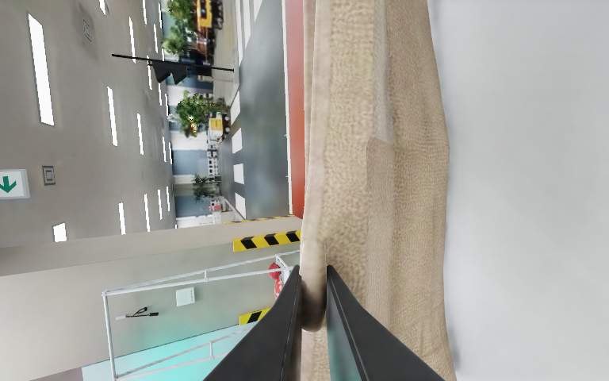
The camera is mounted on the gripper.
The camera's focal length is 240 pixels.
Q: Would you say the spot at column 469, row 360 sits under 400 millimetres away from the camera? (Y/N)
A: Y
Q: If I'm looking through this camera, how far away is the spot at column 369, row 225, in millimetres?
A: 108 millimetres
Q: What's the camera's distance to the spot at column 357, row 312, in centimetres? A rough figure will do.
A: 6 centimetres
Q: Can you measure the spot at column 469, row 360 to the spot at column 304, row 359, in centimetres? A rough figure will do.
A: 17 centimetres
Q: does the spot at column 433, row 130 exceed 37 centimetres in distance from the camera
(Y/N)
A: N
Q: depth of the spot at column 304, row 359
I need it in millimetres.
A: 112 millimetres
